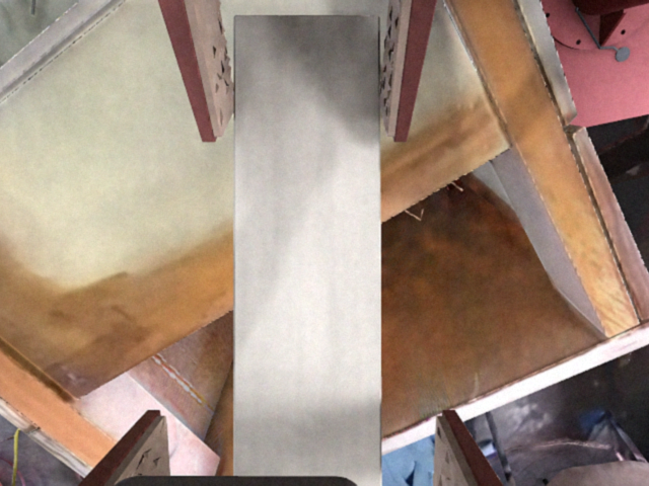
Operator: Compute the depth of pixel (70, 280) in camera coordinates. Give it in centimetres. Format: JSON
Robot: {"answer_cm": 23.3}
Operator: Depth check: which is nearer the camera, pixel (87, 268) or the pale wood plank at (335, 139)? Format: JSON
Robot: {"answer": "pale wood plank at (335, 139)"}
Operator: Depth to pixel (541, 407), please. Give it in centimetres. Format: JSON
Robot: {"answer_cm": 146.8}
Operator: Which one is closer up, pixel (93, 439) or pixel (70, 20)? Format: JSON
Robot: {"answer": "pixel (70, 20)"}
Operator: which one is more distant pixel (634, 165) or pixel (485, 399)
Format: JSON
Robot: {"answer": "pixel (634, 165)"}
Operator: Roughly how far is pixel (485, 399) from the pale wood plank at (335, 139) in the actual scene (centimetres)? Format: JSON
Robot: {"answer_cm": 22.3}
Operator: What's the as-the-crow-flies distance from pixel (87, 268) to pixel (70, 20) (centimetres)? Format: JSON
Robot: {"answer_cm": 13.0}
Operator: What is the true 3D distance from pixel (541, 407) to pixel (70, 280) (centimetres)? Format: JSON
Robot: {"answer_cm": 169.9}
